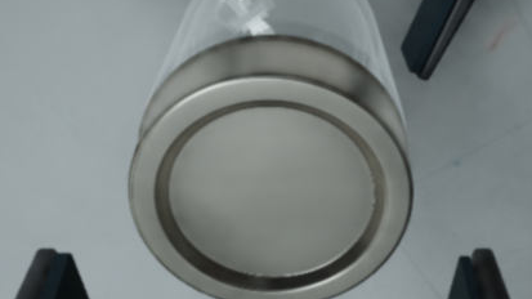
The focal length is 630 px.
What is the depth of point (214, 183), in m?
0.157
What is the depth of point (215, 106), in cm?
14.1
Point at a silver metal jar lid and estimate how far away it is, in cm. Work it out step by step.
Location: (309, 150)
Opposite edges: (130, 171), (410, 171)
Apparent size = 410 - 130 = 280 px
Actual size ≈ 6.7 cm
Distance = focal length × actual size / apparent size = 630 × 6.7 / 280 = 15.1 cm
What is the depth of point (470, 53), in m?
0.246
